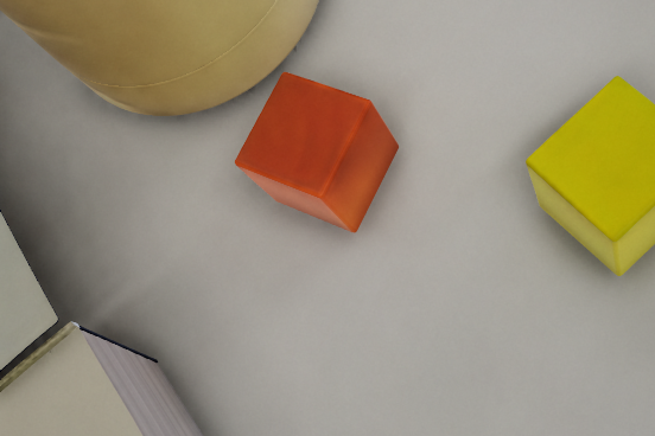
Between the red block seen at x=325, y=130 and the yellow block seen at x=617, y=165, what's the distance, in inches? 3.0 inches
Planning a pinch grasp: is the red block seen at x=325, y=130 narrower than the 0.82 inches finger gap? No
